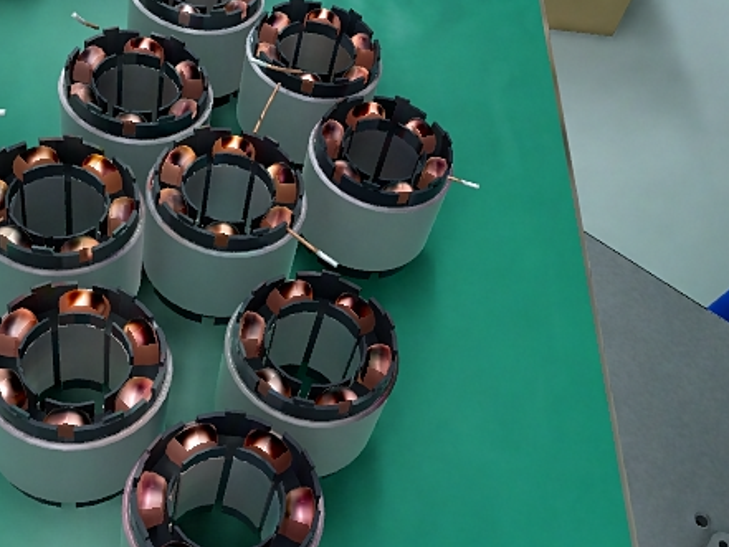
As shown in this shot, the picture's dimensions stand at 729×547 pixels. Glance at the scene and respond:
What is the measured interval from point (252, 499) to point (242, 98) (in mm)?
142

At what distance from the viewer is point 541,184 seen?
1.164 feet

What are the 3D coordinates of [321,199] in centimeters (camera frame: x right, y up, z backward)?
(-1.3, 2.2, -28.8)

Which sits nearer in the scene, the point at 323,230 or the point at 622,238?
the point at 323,230

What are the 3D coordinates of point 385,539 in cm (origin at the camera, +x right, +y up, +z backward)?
(0.6, -7.0, -25.7)

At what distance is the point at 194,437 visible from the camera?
0.717ft

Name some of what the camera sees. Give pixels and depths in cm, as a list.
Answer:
- stator (270, 344): 25.9 cm

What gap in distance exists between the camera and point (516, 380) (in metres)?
0.298

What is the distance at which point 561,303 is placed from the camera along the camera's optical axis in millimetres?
322

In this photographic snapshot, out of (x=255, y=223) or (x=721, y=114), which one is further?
(x=721, y=114)

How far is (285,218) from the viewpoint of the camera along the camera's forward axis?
265mm

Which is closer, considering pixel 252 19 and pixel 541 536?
pixel 541 536

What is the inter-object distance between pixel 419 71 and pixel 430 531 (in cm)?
18.8

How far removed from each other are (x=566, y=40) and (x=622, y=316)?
1.025 metres

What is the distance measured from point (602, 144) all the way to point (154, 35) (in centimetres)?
133.2

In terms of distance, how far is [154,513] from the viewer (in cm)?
20.8

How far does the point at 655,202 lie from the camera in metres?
1.492

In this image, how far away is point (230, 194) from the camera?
0.289 metres
